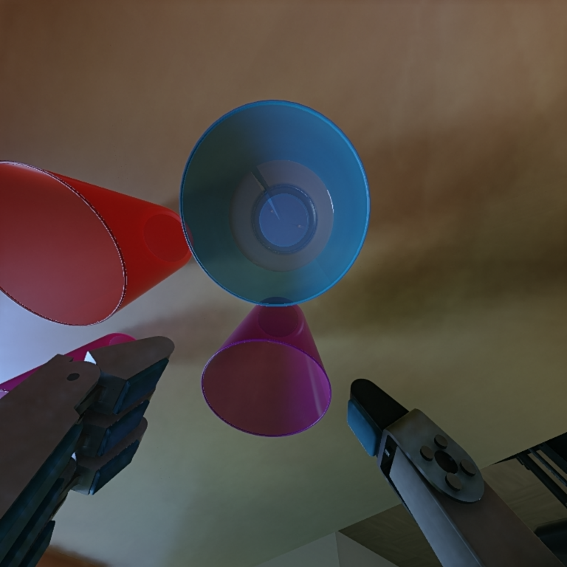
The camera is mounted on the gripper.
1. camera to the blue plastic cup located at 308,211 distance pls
4.3 inches
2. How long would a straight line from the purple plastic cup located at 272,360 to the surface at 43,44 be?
11.5 inches
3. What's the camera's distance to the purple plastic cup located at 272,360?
6.8 inches
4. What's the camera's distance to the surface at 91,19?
4.6 inches
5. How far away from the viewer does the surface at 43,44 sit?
4.9 inches
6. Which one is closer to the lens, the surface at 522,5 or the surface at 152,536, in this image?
the surface at 522,5
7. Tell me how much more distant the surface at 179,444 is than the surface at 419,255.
4.4 inches
